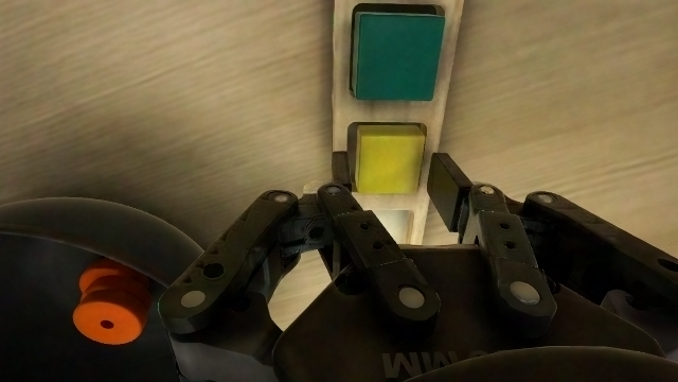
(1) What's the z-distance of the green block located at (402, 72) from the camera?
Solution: ~6 inches
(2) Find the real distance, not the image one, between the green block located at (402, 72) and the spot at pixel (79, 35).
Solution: ~6 inches
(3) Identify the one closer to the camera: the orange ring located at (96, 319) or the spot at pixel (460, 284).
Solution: the spot at pixel (460, 284)
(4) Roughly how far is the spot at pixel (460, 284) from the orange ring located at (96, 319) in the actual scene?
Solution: ~8 inches
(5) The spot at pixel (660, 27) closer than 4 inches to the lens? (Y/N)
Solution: N
